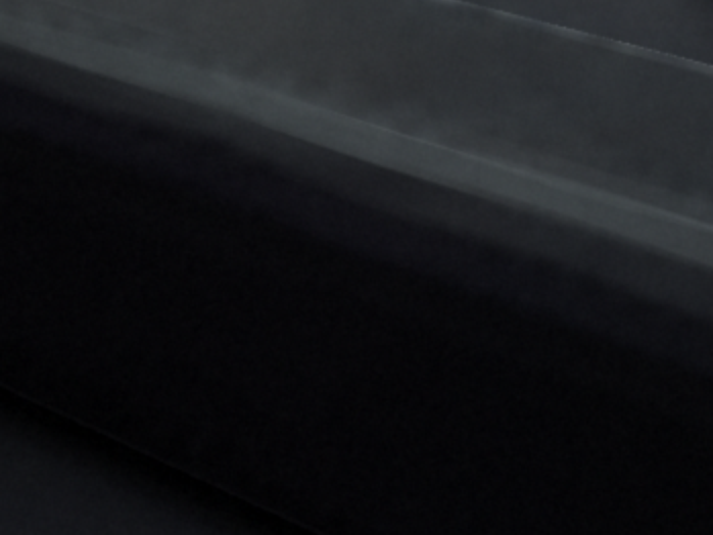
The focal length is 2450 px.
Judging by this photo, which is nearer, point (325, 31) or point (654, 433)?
point (654, 433)

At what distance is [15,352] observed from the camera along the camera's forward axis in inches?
8.04

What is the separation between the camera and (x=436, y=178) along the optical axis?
16.8cm

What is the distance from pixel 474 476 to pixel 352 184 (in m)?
0.022

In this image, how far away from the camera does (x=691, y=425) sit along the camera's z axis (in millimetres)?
152

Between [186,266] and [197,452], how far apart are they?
0.016m

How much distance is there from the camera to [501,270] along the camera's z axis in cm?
16.2

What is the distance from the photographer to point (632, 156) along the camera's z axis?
16.6 centimetres

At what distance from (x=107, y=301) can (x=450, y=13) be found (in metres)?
0.036

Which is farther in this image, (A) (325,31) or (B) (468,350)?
(A) (325,31)

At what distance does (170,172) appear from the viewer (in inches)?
7.21

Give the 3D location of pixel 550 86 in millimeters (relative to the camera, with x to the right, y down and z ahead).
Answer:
(14, -13, 180)

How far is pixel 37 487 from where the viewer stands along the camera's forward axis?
0.666ft

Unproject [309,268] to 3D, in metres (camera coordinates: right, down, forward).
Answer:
(-0.003, 0.000, 0.174)

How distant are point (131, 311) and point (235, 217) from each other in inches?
0.64

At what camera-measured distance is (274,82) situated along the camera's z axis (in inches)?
7.21
